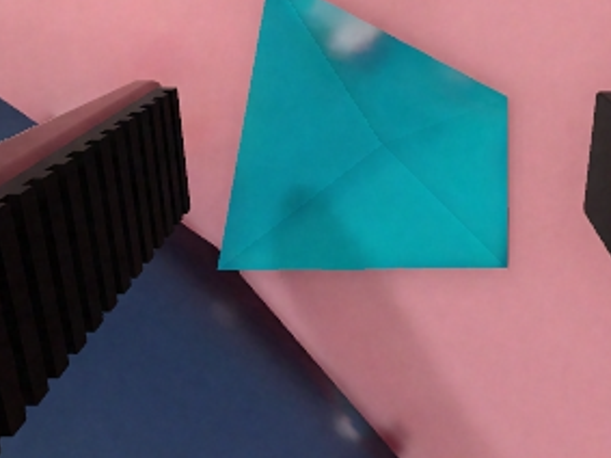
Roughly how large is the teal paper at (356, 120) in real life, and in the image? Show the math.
Real size ≈ 5.5 cm
Opposite edges: (243, 120), (506, 120)
Apparent size = 506 − 243 = 263 px
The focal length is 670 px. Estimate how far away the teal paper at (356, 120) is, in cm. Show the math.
Distance from the camera = focal length × real size ÷ apparent size = 670 × 5.5 ÷ 263 = 14.0 cm
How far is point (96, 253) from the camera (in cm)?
7.7
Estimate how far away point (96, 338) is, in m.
0.14
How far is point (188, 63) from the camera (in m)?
0.14
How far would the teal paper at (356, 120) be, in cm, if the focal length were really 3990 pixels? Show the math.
Distance from the camera = focal length × real size ÷ apparent size = 3990 × 5.5 ÷ 263 = 83.4 cm
